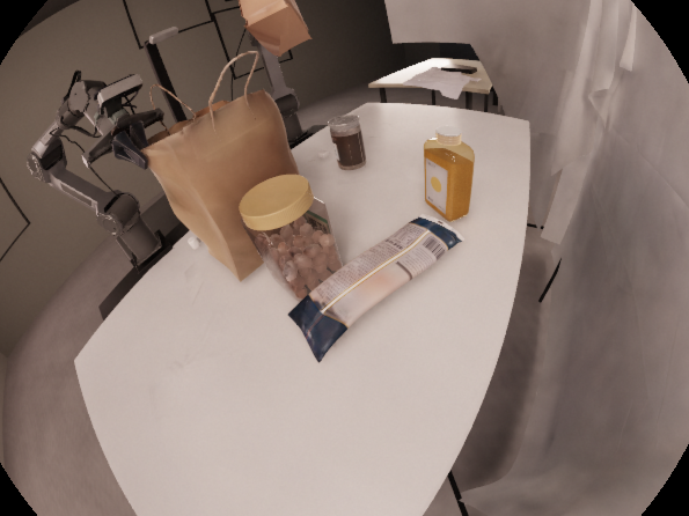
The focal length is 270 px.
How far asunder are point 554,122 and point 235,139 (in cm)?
111.5

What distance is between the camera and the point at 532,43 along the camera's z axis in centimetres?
61.6

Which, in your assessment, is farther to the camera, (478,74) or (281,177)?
(478,74)

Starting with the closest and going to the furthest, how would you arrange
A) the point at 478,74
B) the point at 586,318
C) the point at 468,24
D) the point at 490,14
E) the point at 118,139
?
the point at 118,139 < the point at 586,318 < the point at 490,14 < the point at 468,24 < the point at 478,74

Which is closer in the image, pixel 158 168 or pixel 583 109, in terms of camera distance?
pixel 158 168

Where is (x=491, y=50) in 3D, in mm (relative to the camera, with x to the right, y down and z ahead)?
(607, -856, 768)

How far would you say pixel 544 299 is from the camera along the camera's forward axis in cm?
105.8

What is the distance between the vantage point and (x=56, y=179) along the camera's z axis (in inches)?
14.05

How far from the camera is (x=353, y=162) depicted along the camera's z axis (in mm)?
624

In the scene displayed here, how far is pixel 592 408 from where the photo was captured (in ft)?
1.183

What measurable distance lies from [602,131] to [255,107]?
114.5cm

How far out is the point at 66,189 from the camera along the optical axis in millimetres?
380

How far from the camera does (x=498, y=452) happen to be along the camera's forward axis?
0.685m

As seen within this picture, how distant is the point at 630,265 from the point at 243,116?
0.861m

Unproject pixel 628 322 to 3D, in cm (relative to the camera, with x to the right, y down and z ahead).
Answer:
(61.9, 13.4, 34.4)

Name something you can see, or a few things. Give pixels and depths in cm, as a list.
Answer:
- bottle cap (448, 134): 35.7 cm
- clear jar (287, 251): 32.0 cm
- paper shopping bag (199, 186): 33.3 cm
- yellow bottle (453, 178): 38.4 cm
- food packet (389, 262): 38.0 cm

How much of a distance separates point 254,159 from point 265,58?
55.1cm

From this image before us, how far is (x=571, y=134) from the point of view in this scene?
721mm
